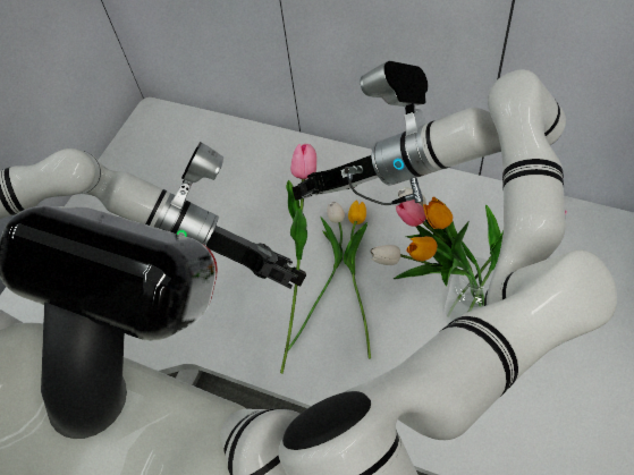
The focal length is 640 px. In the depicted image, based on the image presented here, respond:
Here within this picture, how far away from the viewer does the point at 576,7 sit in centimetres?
96.3

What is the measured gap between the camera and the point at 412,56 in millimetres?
1158

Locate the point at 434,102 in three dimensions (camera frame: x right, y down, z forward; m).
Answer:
(0.227, -0.260, 1.233)

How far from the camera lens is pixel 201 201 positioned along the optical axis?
4.462 feet

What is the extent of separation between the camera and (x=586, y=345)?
1.117 metres

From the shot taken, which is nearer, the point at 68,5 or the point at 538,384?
the point at 538,384

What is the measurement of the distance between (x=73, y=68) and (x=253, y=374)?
2.345ft

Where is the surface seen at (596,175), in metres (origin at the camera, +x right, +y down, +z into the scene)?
(0.537, -0.120, 1.228)

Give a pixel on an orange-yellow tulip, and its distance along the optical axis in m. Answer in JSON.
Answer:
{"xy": [437, 209], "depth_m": 0.911}

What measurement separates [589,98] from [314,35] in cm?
50.1

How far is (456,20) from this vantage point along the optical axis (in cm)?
106.4

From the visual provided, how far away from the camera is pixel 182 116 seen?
4.923 feet

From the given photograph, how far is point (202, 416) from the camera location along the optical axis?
55.0cm

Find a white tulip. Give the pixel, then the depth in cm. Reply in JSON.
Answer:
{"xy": [334, 213], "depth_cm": 125.4}

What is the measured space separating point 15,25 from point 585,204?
44.05 inches

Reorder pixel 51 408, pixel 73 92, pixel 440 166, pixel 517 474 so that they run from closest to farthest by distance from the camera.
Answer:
pixel 51 408, pixel 440 166, pixel 517 474, pixel 73 92

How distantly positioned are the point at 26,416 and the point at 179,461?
0.495 ft

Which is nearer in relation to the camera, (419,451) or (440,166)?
(440,166)

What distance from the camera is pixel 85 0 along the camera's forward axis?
1.282 m
